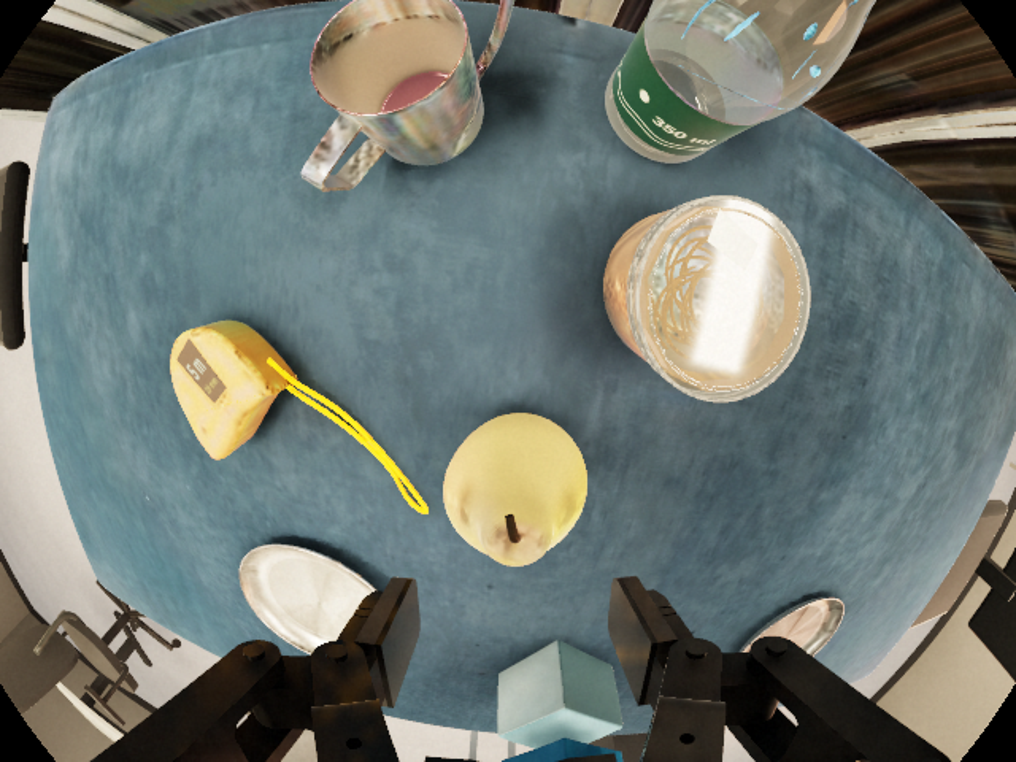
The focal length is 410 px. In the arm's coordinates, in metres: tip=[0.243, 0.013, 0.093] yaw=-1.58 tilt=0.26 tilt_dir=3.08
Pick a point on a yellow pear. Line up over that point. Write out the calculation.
Yellow pear: at (504, 494)
Where the gripper would land: (514, 552)
Offset right in the picture ≈ -0.004 m
Offset up in the picture ≈ 0.015 m
Picture right, in the arm's axes = (cos(yaw), sin(yaw)) = (cos(-1.58), sin(-1.58)) = (-0.009, -1.000)
Picture up, in the arm's axes = (-sin(yaw), cos(yaw)) = (1.000, -0.009)
Move = offset right × picture right + offset up × picture up = -0.004 × (-0.009, -1.000) + 0.015 × (1.000, -0.009) = (0.015, 0.004) m
Goal = tip + move = (0.243, 0.013) + (0.015, 0.004) = (0.258, 0.017) m
Distance to move = √(0.015² + 0.004²) = 0.016 m
Lined up before moving (within 0.02 m)? 0.016 < 0.02, so yes
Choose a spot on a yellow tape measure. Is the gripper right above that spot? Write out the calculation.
Yellow tape measure: at (229, 407)
Where the gripper would land: (514, 552)
Offset right in the picture ≈ -0.155 m
Offset up in the picture ≈ 0.033 m
Picture right, in the arm's axes = (cos(yaw), sin(yaw)) = (cos(-1.58), sin(-1.58)) = (-0.009, -1.000)
Picture up, in the arm's axes = (-sin(yaw), cos(yaw)) = (1.000, -0.009)
Move = offset right × picture right + offset up × picture up = -0.155 × (-0.009, -1.000) + 0.033 × (1.000, -0.009) = (0.034, 0.155) m
Goal = tip + move = (0.243, 0.013) + (0.034, 0.155) = (0.277, 0.168) m
Distance to move = √(0.034² + 0.155²) = 0.159 m
Lined up (within 0.02 m)? 0.159 ≥ 0.02, so no
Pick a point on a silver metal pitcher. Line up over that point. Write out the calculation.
Silver metal pitcher: at (388, 50)
Where the gripper would land: (514, 552)
Offset right in the picture ≈ -0.055 m
Offset up in the picture ≈ 0.202 m
Picture right, in the arm's axes = (cos(yaw), sin(yaw)) = (cos(-1.58), sin(-1.58)) = (-0.009, -1.000)
Picture up, in the arm's axes = (-sin(yaw), cos(yaw)) = (1.000, -0.009)
Move = offset right × picture right + offset up × picture up = -0.055 × (-0.009, -1.000) + 0.202 × (1.000, -0.009) = (0.202, 0.053) m
Goal = tip + move = (0.243, 0.013) + (0.202, 0.053) = (0.445, 0.066) m
Distance to move = √(0.202² + 0.053²) = 0.209 m
Lined up before moving (within 0.02 m)? 0.209 ≥ 0.02, so no
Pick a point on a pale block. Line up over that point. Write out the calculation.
Pale block: at (581, 707)
Where the gripper would land: (514, 552)
Offset right in the picture ≈ 0.049 m
Offset up in the picture ≈ -0.183 m
Picture right, in the arm's axes = (cos(yaw), sin(yaw)) = (cos(-1.58), sin(-1.58)) = (-0.009, -1.000)
Picture up, in the arm's axes = (-sin(yaw), cos(yaw)) = (1.000, -0.009)
Move = offset right × picture right + offset up × picture up = 0.049 × (-0.009, -1.000) + (-0.183) × (1.000, -0.009) = (-0.183, -0.047) m
Goal = tip + move = (0.243, 0.013) + (-0.183, -0.047) = (0.060, -0.034) m
Distance to move = √((-0.183)² + (-0.047)²) = 0.189 m
Lined up before moving (within 0.02 m)? 0.189 ≥ 0.02, so no
